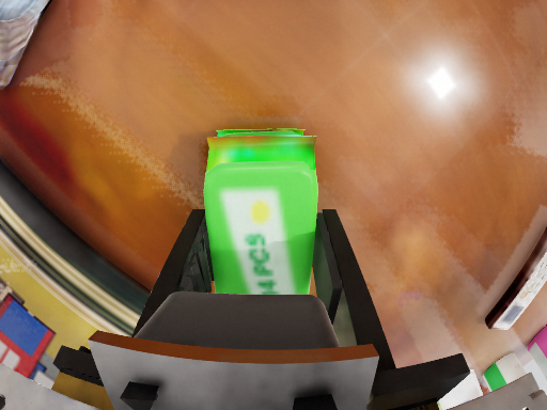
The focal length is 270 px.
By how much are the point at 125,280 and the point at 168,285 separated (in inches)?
4.78

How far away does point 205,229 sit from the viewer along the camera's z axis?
4.24 inches

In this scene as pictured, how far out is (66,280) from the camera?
0.149 m

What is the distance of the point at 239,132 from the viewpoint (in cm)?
13.0

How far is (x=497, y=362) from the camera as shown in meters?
0.264

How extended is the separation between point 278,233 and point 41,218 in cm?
17.4

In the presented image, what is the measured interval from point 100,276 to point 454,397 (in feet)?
1.383

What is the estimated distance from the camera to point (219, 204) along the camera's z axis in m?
0.103

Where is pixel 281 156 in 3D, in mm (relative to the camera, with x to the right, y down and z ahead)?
(3, -19, 104)

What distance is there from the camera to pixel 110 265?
0.169m

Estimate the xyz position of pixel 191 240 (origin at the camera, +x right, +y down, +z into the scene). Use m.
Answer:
(-0.031, 0.014, 0.100)

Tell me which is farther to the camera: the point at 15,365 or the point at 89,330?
the point at 89,330

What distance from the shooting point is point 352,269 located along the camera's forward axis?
0.282ft

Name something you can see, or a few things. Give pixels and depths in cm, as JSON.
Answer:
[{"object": "green rectangular pack", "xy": [241, 213], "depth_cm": 10.4}]

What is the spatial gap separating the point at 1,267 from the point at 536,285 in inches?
18.51

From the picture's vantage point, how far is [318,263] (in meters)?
0.108

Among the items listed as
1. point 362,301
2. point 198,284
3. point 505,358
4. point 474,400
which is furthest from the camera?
point 505,358

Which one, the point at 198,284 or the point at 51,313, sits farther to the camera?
the point at 51,313
